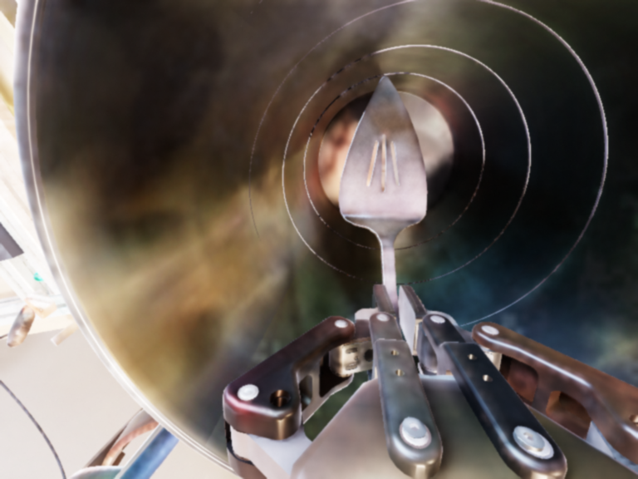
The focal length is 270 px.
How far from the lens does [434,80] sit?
0.240 m

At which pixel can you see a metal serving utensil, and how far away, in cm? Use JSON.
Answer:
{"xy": [388, 118], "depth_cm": 19.5}

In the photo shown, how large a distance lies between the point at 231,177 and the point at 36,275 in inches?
19.23

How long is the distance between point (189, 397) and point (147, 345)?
3.5 centimetres

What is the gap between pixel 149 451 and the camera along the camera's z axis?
342 mm

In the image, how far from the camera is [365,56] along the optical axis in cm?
19.5

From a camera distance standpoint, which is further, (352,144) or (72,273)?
(352,144)

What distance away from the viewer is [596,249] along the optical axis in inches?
6.61

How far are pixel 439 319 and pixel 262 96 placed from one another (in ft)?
0.487

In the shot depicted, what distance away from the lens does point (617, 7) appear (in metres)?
0.109

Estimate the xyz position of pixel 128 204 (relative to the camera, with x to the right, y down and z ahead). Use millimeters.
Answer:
(-75, -14, 107)

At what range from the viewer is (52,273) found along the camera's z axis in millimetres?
91

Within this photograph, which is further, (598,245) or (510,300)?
(510,300)

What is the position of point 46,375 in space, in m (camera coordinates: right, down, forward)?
(-1.112, 0.555, 1.112)

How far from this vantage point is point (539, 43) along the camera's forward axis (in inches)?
5.73

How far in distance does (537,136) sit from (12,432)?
5.463 ft

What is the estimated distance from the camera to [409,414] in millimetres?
67

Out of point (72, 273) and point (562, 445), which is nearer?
point (562, 445)
